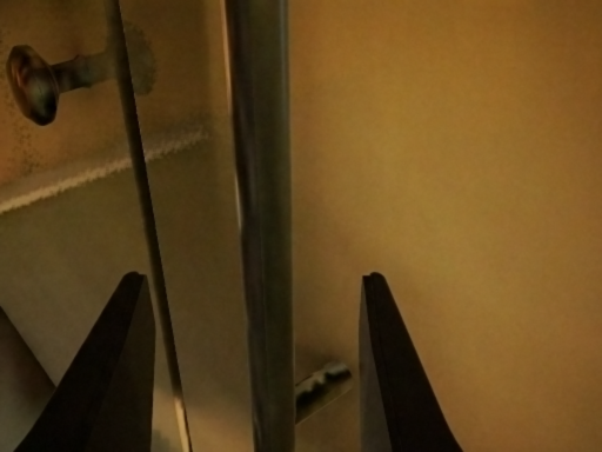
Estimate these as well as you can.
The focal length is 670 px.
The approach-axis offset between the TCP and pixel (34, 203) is 10.7 in.
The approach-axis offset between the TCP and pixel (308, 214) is 2.8 in.
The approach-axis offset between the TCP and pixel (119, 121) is 6.1 in.
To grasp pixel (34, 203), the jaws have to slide left.
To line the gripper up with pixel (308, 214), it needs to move 0.3 in right.
